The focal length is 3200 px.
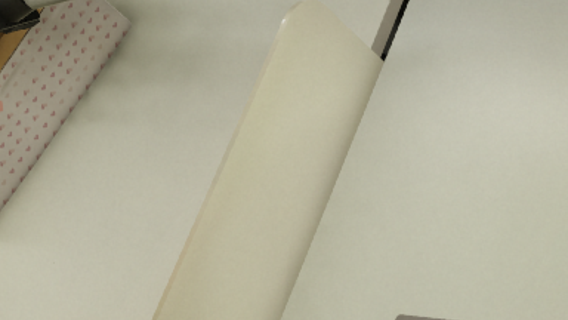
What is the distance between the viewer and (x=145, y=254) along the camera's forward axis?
441.4cm

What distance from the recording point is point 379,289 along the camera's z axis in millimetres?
4116

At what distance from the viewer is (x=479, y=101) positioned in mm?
4178

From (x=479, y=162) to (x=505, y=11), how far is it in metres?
0.232

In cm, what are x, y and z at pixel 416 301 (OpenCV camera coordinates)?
(16.8, 17.9, 406.7)

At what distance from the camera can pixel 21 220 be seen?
460.9 centimetres

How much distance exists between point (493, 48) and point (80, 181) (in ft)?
2.276

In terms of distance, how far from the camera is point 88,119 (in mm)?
4633

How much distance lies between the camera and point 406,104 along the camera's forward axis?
4257mm

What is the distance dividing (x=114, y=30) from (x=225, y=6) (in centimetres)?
18.7

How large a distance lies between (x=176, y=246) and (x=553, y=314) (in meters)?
0.669

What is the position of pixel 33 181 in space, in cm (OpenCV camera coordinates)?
(-36.3, 3.1, 463.6)

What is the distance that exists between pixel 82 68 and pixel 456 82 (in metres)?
0.673

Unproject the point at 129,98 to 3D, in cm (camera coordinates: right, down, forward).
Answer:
(-22.2, -8.8, 460.1)

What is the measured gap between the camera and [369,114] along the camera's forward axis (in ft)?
14.072

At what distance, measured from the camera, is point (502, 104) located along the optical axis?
4.151 m

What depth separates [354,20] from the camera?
14.438ft

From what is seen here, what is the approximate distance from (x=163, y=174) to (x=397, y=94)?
0.391 meters
